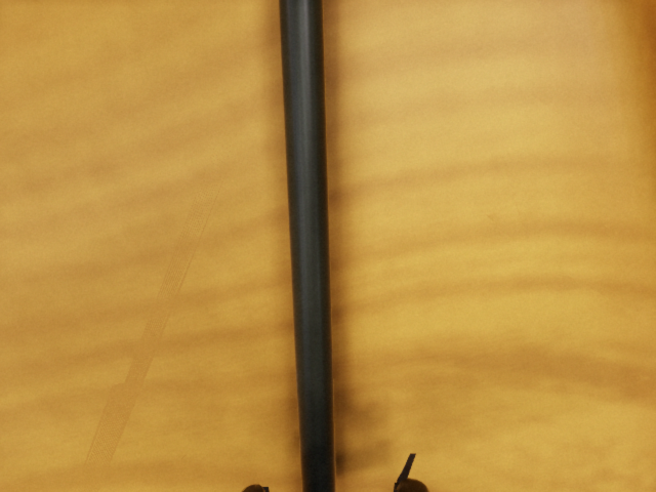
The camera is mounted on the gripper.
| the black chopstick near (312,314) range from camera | 3.4 inches |
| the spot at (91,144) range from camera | 3.1 inches |
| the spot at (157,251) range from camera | 3.5 inches |
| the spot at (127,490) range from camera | 4.7 inches |
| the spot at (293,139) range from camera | 2.9 inches |
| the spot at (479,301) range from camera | 3.6 inches |
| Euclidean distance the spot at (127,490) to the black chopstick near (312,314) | 2.1 inches |
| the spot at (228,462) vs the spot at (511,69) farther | the spot at (228,462) |
